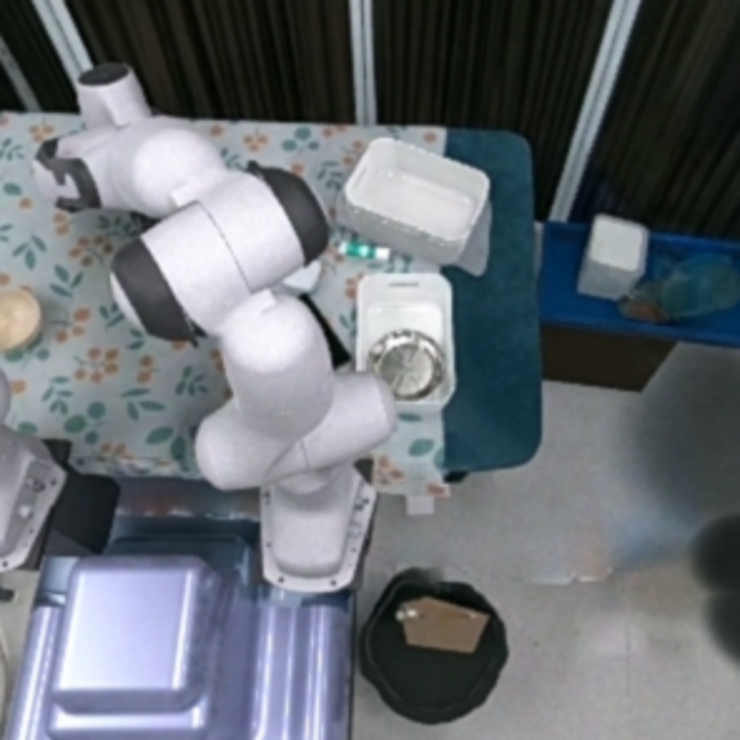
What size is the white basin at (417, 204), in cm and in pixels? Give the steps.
Real span: about 26.4 cm
Edge pixels: (356, 168), (488, 217)
Span in the image = sqrt((488 - 356)^2 + (217 - 168)^2) = 141 px
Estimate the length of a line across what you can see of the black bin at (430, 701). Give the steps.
Real span: about 27.9 cm
Edge pixels: (373, 610), (496, 680)
Span in the image = sqrt((496 - 373)^2 + (680 - 610)^2) = 142 px
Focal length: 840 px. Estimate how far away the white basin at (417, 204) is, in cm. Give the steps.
Depth = focal length * real span / span in the image = 840 * 26.4 / 141 = 157.3 cm
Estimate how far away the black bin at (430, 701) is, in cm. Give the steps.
Depth = focal length * real span / span in the image = 840 * 27.9 / 142 = 165.0 cm
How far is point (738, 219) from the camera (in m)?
2.131
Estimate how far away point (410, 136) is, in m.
1.734
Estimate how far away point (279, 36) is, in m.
2.055
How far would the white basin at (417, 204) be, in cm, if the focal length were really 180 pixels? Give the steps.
Depth = focal length * real span / span in the image = 180 * 26.4 / 141 = 33.7 cm
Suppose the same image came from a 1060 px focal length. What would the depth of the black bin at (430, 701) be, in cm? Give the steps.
Depth = focal length * real span / span in the image = 1060 * 27.9 / 142 = 208.3 cm
